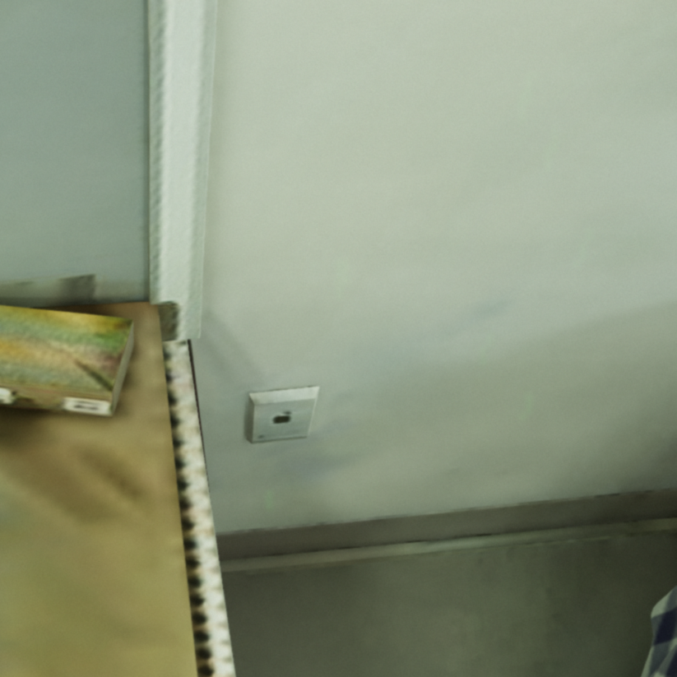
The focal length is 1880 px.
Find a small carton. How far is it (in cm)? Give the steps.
Pixel: (20, 340)
Edges: (30, 409), (41, 309)
Size in the image = sqrt((41 - 30)^2 + (409 - 309)^2) = 101 px
Physical size ≈ 8.8 cm
Depth = focal length * physical size / size in the image = 1880 * 8.8 / 101 = 163.8 cm
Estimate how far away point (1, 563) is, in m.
1.582
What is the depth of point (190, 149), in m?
1.460
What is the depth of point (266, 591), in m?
2.437
